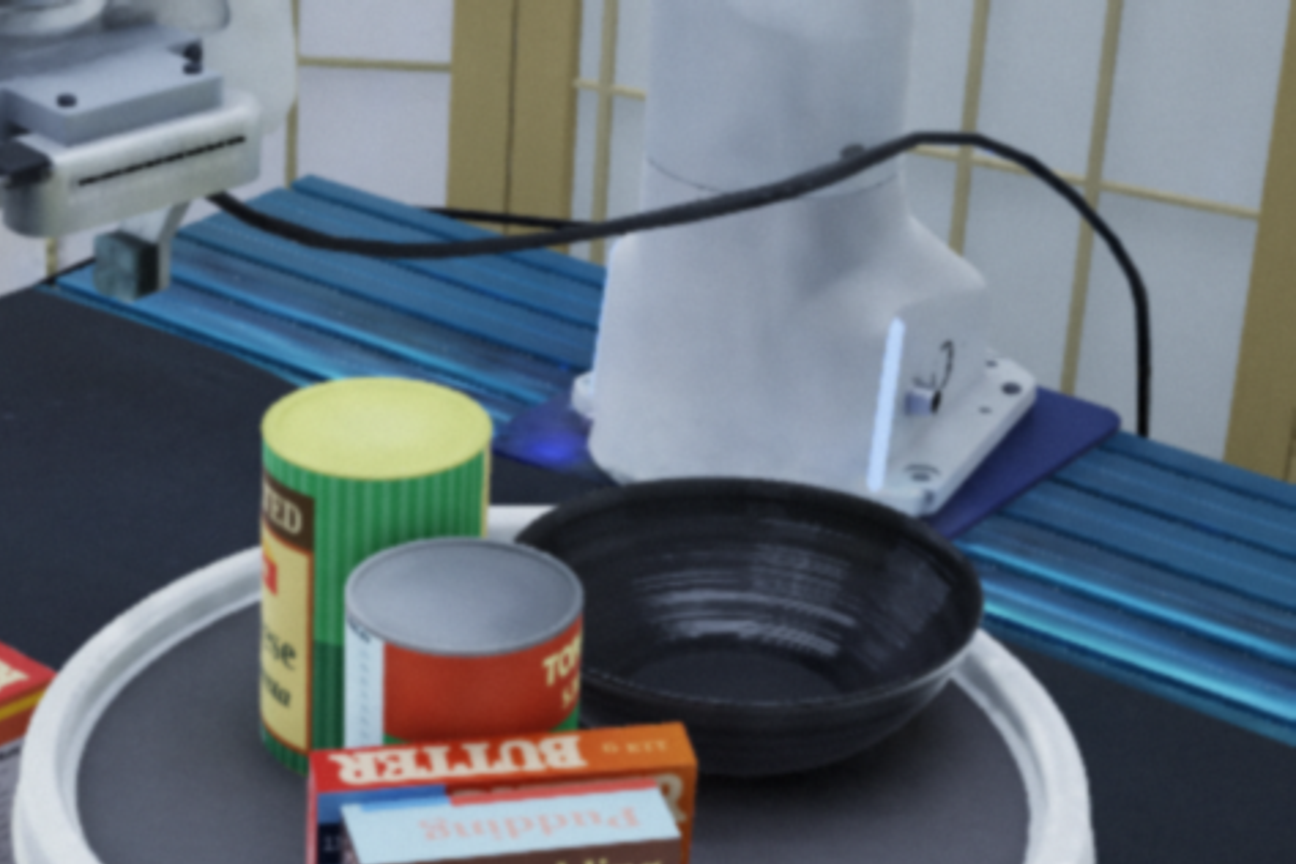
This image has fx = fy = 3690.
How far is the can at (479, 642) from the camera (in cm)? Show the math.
Real size: about 6.2 cm
Edges: (344, 642), (578, 642)
Size in the image = 578 - 344 = 234 px
Depth = focal length * real size / size in the image = 3690 * 6.2 / 234 = 97.8 cm
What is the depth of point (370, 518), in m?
1.011
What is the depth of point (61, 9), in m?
1.063
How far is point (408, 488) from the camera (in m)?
1.008
